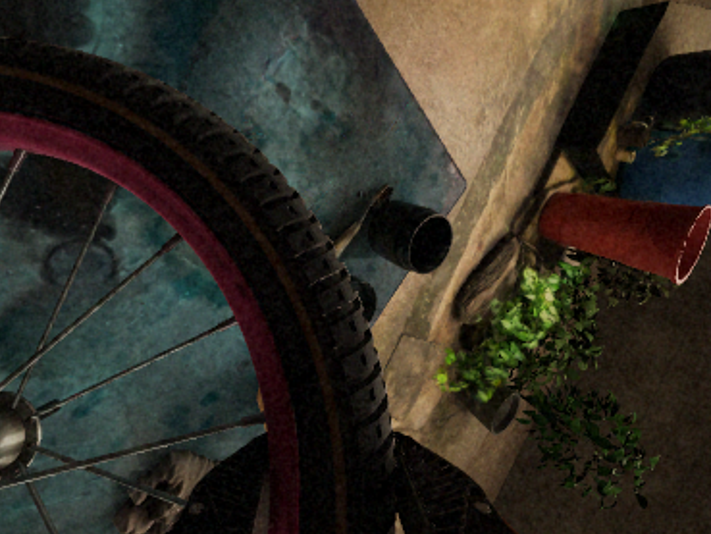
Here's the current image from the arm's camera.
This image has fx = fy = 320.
<question>I want to know how far the dark green jar at column 422, row 228 is from the camera. Spell it out.</question>
<answer>four hundred fifty-two millimetres</answer>
<question>Judging by the image, how wide do you think the dark green jar at column 422, row 228 is? Spell it out.</question>
<answer>one hundred twelve millimetres</answer>
<question>What's the distance from my viewpoint to the beige toothbrush? Spell it out.</question>
<answer>four hundred seventeen millimetres</answer>
